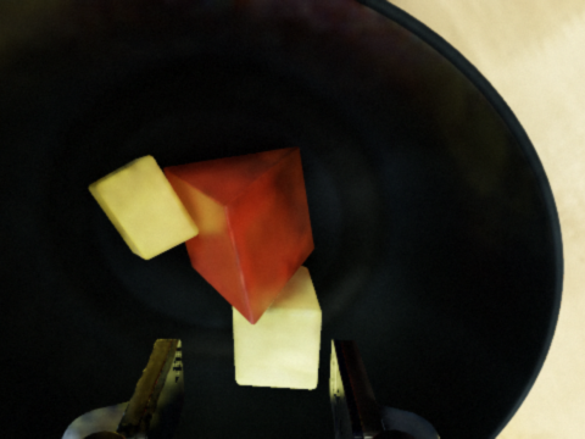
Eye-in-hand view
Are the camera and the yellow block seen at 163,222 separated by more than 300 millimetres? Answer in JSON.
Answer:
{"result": false}
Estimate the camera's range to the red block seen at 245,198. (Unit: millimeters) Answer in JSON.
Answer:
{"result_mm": 127}
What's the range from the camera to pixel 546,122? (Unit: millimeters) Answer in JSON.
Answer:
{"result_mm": 162}
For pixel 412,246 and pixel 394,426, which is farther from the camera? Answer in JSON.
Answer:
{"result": "pixel 412,246"}
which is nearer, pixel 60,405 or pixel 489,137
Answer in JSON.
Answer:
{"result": "pixel 489,137"}
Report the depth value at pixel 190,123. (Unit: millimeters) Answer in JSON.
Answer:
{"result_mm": 149}
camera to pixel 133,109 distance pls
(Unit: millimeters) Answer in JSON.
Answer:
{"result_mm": 145}
